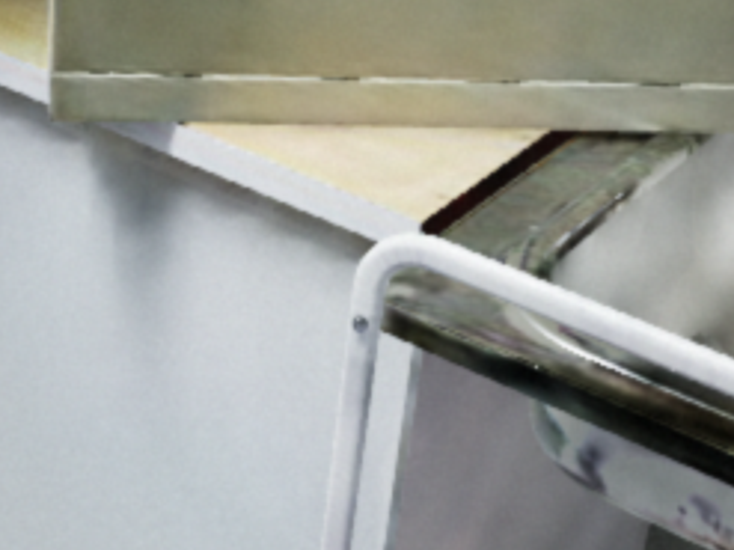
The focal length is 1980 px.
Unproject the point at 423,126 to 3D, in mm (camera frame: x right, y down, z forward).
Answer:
(41, -110, 1472)

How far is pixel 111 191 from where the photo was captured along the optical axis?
5.054ft

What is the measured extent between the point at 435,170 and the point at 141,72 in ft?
0.73

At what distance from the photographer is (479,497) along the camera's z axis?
65.76 inches

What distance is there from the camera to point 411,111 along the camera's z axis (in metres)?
1.46

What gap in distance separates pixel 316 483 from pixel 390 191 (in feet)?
0.90

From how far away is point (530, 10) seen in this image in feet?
4.71

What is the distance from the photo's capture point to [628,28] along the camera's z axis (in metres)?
1.45

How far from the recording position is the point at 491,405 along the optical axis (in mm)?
1614

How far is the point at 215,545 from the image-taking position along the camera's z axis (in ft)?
5.38

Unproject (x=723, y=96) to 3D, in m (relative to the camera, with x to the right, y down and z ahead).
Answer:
(0.264, -0.132, 1.496)

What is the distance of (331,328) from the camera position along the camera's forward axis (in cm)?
146.9

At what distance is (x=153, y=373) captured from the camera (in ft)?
5.24

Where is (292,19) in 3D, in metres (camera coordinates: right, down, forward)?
(-0.053, -0.182, 1.411)

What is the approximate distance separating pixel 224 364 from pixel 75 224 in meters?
0.17

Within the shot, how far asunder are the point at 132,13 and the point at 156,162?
148 millimetres
